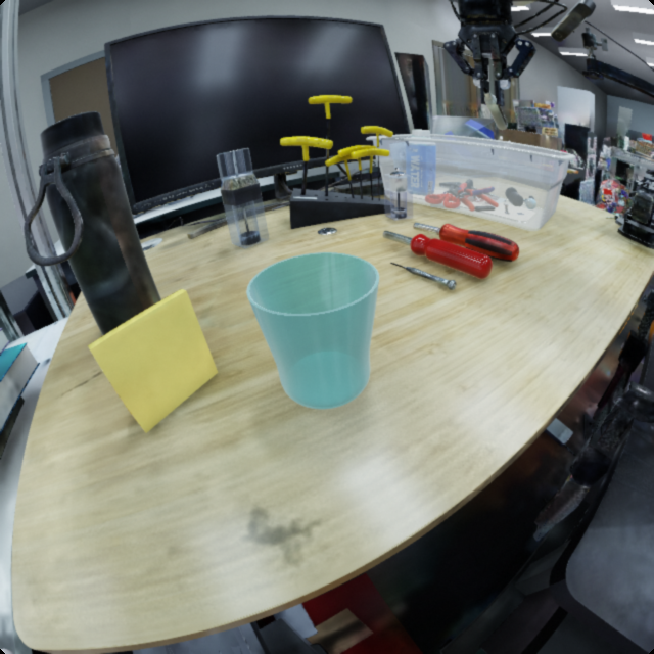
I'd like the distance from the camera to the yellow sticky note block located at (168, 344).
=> 19 cm
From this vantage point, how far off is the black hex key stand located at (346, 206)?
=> 53 cm
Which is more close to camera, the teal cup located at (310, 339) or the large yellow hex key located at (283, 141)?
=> The teal cup
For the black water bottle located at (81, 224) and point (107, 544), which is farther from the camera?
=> The black water bottle located at (81, 224)
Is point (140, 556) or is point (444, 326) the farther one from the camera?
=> Point (444, 326)
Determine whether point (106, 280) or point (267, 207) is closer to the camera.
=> Point (106, 280)
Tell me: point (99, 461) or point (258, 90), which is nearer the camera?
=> Point (99, 461)
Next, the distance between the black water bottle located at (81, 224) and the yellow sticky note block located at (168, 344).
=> 13 cm
